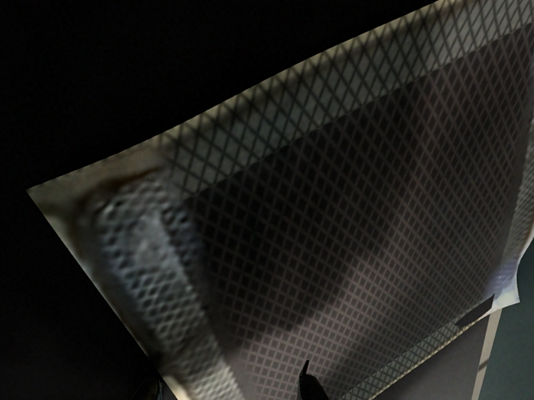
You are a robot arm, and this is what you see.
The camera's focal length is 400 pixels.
Prompt: To get the tool pointing straight at the surface at (354, 69), which way do I go and by how much?
Response: right 2.5 centimeters; up 7.5 centimeters

Prompt: Required end-effector translation to the surface at (363, 294)?
Response: right 4.0 centimeters; up 0.5 centimeters; forward 3.1 centimeters

Prompt: Along the gripper's pointing direction, how far is the fingertip plane from the surface at (393, 312)?
Response: 4.0 centimeters

Prompt: Which way to the surface at (393, 312) from the tool tip, left or right?
Response: right

Prompt: how far forward along the gripper's axis is the surface at (354, 69) relative to the finger tips
Response: 1.8 centimeters

